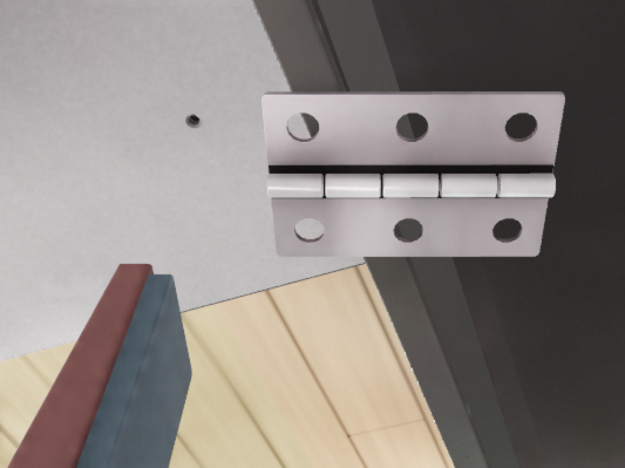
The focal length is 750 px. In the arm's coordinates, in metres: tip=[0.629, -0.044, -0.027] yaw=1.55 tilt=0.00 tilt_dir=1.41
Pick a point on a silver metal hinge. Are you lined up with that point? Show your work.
Silver metal hinge: pixel (455, 173)
Spot straight below the gripper: (420, 195)
Offset right in the picture ≈ 0.006 m
Offset up in the picture ≈ 0.004 m
Picture right, in the arm's axes = (cos(yaw), sin(yaw)) = (cos(1.55), sin(1.55)) = (0.021, 1.000)
Picture up, in the arm's axes = (-sin(yaw), cos(yaw)) = (-1.000, 0.021)
Move = offset right × picture right + offset up × picture up = 0.006 × (0.021, 1.000) + 0.004 × (-1.000, 0.021) = (-0.004, 0.006) m
Target = tip + move = (0.629, -0.044) + (-0.004, 0.006) = (0.625, -0.038) m
Length of the move = √((-0.004)² + 0.006²) = 0.007 m
Lined up (within 0.02 m)? 0.007 < 0.02, so yes
